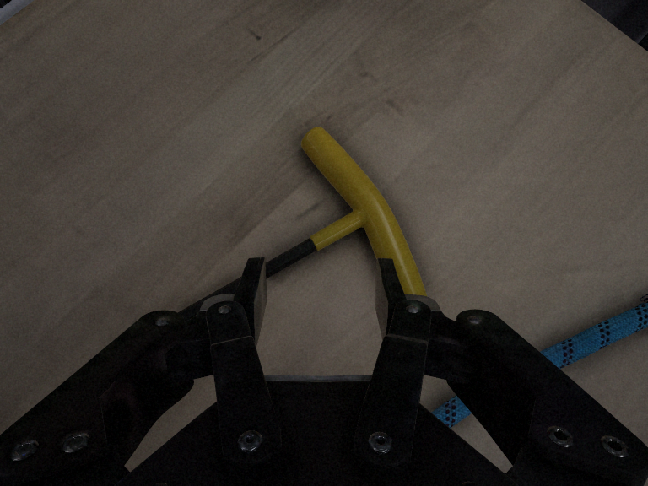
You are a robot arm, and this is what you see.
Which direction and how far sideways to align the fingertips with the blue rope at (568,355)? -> 14.5cm right
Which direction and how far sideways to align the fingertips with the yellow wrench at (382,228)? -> 3.7cm right
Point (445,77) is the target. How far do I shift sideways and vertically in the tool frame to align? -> 8.7cm right, then 7.4cm up
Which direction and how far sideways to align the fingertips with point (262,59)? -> 4.2cm left
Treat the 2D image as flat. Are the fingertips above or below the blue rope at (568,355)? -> above
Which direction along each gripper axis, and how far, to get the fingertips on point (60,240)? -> 16.6cm left, then 1.9cm down, then 8.1cm forward
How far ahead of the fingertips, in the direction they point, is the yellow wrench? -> 7.1cm
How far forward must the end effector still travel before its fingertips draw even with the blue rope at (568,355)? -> 3.4cm
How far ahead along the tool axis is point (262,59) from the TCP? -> 16.0cm
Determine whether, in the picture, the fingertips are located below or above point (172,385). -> above
